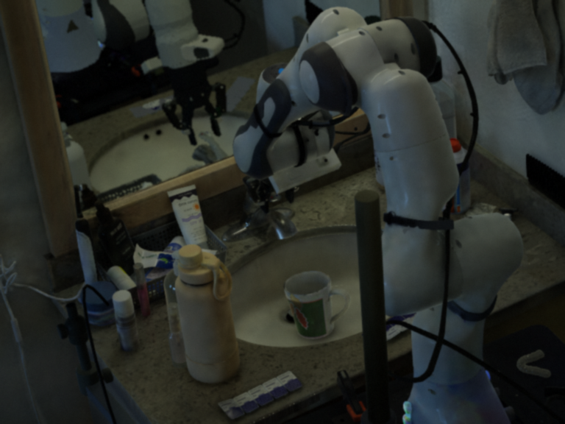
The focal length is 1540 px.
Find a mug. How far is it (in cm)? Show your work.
Position in the image: (301, 286)
Endpoints: (309, 271), (330, 333)
Size in the image = sqrt((330 - 309)^2 + (333 - 271)^2) = 65 px
True size ≈ 12.9 cm
Depth = focal length * true size / size in the image = 1540 * 12.9 / 65 = 305.6 cm
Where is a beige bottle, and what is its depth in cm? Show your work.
Position in the image: (207, 352)
Endpoints: (182, 331), (233, 323)
Size in the image = sqrt((233 - 182)^2 + (331 - 323)^2) = 52 px
True size ≈ 9.1 cm
Depth = focal length * true size / size in the image = 1540 * 9.1 / 52 = 269.5 cm
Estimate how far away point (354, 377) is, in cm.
269.6
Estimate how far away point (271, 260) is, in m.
3.082
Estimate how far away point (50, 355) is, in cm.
307.5
